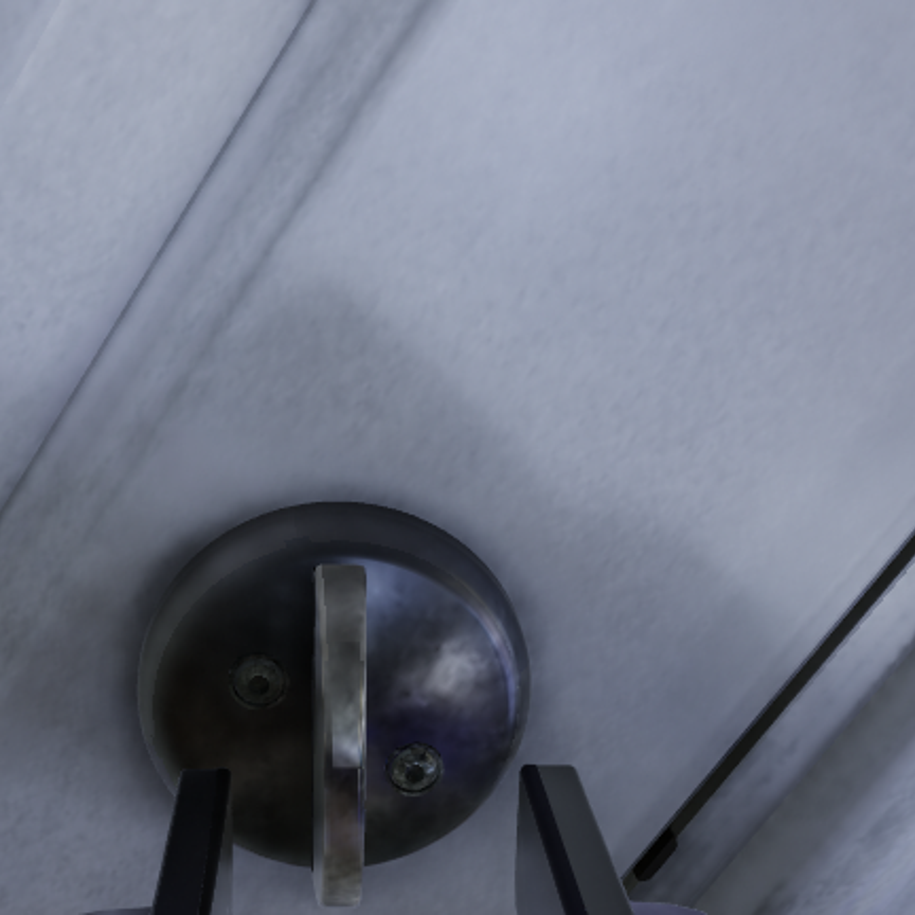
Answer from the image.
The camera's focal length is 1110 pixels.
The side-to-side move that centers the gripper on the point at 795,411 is 0.065m right.
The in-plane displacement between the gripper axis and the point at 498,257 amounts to 0.018m right and 0.072m up.
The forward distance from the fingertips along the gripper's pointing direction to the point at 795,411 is 0.034m.
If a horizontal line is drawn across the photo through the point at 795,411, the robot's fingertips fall below it.
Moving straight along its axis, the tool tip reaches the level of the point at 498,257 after 0.032m.
